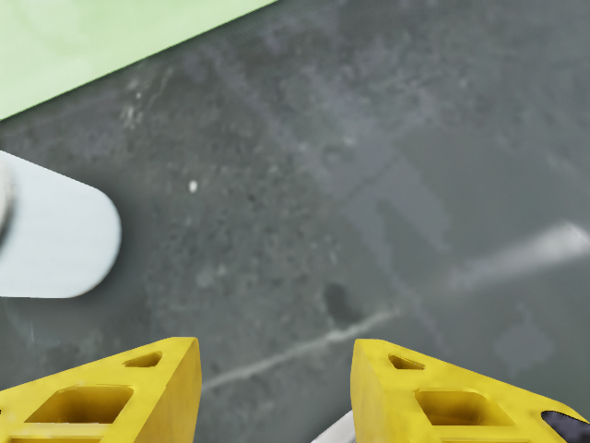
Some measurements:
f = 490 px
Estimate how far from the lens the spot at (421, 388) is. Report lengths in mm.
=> The spot at (421, 388) is at a depth of 73 millimetres.
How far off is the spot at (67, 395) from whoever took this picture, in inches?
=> From where the picture was taken, the spot at (67, 395) is about 2.8 inches away.
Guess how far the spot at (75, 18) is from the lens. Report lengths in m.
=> From the viewpoint of this photo, the spot at (75, 18) is 0.250 metres away.
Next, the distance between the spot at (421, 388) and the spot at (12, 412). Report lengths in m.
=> distance from the spot at (421, 388) to the spot at (12, 412) is roughly 0.057 metres
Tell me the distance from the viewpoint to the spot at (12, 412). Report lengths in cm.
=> The spot at (12, 412) has a depth from the camera of 6.4 centimetres.
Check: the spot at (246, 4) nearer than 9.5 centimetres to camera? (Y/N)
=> N
